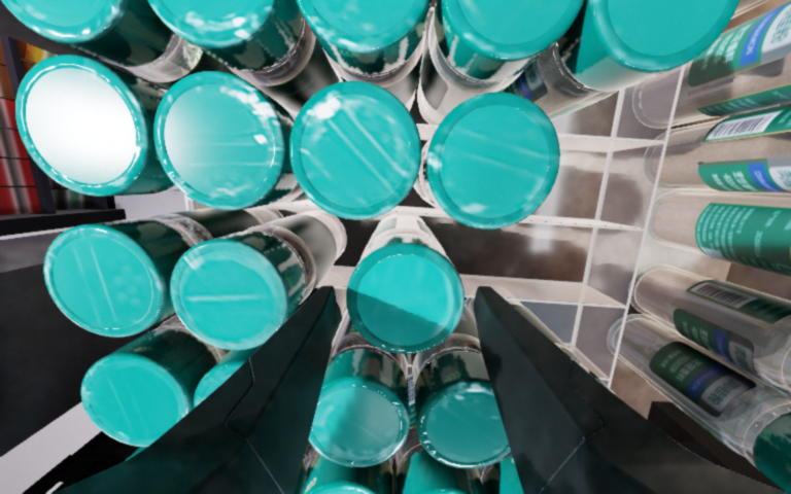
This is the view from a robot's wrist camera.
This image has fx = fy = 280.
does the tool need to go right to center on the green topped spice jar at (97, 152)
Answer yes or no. no
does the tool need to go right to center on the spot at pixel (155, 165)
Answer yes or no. no
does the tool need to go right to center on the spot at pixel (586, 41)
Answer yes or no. yes
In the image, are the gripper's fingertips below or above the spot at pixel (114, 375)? above
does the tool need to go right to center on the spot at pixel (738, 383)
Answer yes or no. yes
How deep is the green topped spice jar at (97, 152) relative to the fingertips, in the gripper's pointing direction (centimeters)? 1.8 cm
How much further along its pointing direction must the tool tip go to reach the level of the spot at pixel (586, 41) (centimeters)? 3.3 cm
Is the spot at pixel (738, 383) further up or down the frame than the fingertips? down
